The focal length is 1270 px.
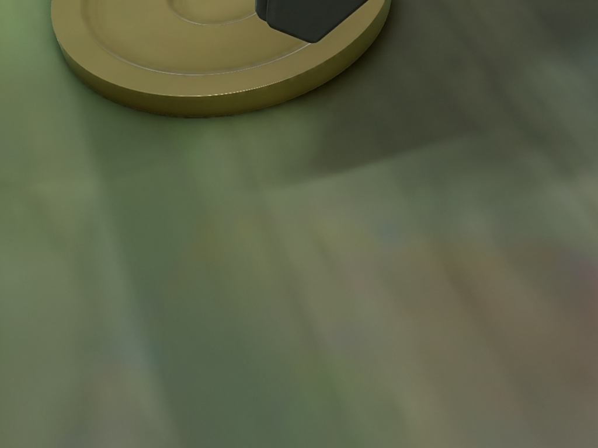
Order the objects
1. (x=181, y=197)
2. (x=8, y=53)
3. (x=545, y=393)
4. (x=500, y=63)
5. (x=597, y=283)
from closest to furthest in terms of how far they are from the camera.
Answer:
(x=545, y=393) < (x=597, y=283) < (x=181, y=197) < (x=500, y=63) < (x=8, y=53)

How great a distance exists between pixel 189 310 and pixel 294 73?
0.280ft

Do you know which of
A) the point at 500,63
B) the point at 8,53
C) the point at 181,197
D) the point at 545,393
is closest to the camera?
the point at 545,393

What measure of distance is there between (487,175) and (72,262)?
0.383 ft

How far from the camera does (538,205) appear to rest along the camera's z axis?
1.125ft

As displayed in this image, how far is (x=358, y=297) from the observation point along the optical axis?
1.076ft

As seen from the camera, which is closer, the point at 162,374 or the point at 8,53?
the point at 162,374

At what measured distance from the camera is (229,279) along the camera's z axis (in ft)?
1.106

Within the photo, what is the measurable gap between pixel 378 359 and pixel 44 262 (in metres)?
0.098

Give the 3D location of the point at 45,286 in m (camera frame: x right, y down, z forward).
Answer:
(-0.068, 0.017, 0.342)

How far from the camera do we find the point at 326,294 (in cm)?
33.0

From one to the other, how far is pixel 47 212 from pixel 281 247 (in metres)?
0.070

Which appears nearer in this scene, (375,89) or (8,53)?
(375,89)

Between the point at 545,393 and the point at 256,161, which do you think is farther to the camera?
the point at 256,161

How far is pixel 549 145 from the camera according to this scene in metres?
0.358

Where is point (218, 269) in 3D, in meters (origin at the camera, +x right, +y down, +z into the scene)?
(-0.021, 0.012, 0.340)

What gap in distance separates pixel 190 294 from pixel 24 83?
0.356 ft

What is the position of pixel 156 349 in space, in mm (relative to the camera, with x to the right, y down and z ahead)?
(-36, 32, 324)

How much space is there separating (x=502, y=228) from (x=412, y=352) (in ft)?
0.154

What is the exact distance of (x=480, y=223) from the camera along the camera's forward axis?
34.1 cm

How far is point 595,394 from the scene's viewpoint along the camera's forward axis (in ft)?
0.985

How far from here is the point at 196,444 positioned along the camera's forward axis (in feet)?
0.994

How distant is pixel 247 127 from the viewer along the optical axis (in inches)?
14.83
